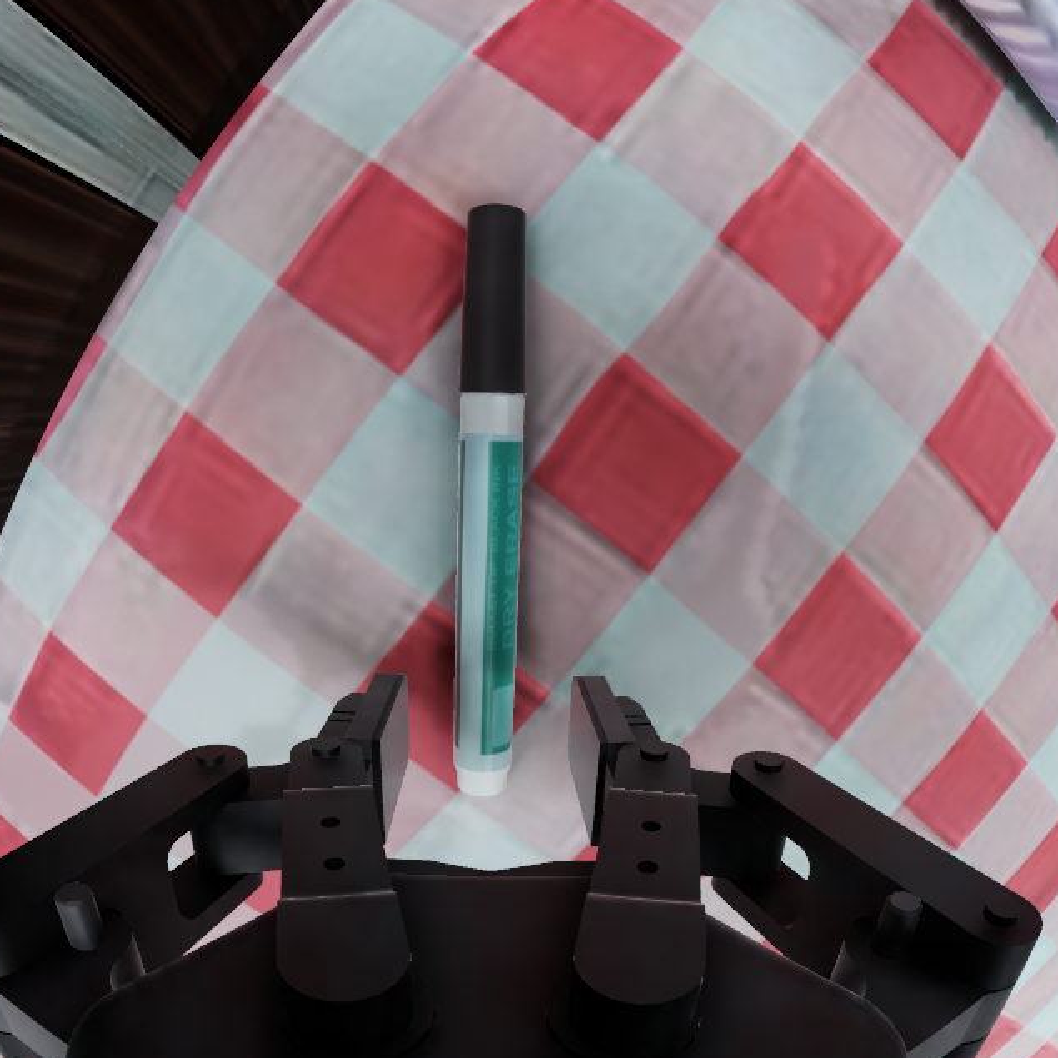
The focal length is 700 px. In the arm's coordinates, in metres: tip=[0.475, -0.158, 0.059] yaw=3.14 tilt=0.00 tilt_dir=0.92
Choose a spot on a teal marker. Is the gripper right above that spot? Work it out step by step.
Teal marker: pixel (482, 603)
Going straight down, the gripper lands at: (489, 695)
Gap right in the picture ≈ -0.002 m
Gap up in the picture ≈ 0.022 m
Picture right, in the arm's axes = (cos(yaw), sin(yaw)) = (cos(3.14), sin(3.14)) = (-1.000, 0.002)
Picture up, in the arm's axes = (-sin(yaw), cos(yaw)) = (-0.002, -1.000)
Move = gap right * picture right + gap up * picture up = -0.002 * (-1.000, 0.002) + 0.022 * (-0.002, -1.000) = (0.002, -0.022) m
Target = tip + move = (0.475, -0.158) + (0.002, -0.022) = (0.477, -0.180) m
Distance to move = sqrt(0.002^2 + (-0.022)^2) = 0.022 m
Lined up (within 0.02 m)? 0.022 >= 0.02, so no
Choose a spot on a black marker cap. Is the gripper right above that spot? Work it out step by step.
Black marker cap: pixel (500, 344)
Going straight down, the gripper lands at: (489, 695)
Gap right in the picture ≈ 0.002 m
Gap up in the picture ≈ 0.082 m
Picture right, in the arm's axes = (cos(yaw), sin(yaw)) = (cos(3.14), sin(3.14)) = (-1.000, 0.002)
Picture up, in the arm's axes = (-sin(yaw), cos(yaw)) = (-0.002, -1.000)
Move = gap right * picture right + gap up * picture up = 0.002 * (-1.000, 0.002) + 0.082 * (-0.002, -1.000) = (-0.002, -0.082) m
Target = tip + move = (0.475, -0.158) + (-0.002, -0.082) = (0.473, -0.240) m
Distance to move = sqrt((-0.002)^2 + (-0.082)^2) = 0.082 m
Lined up (within 0.02 m)? 0.082 >= 0.02, so no
